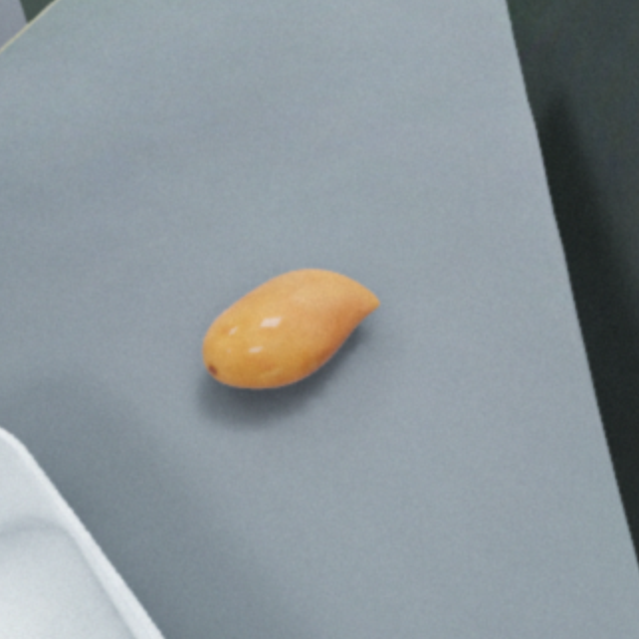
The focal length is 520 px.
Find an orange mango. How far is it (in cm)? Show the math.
Pixel: (269, 341)
Endpoints: (249, 292), (322, 365)
Apparent size = sqrt((322 - 249)^2 + (365 - 292)^2) = 103 px
Physical size: about 6.2 cm
Depth = focal length * physical size / apparent size = 520 * 6.2 / 103 = 31.3 cm
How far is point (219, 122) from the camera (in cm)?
52.2
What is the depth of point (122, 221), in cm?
42.6
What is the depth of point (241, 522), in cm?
28.4
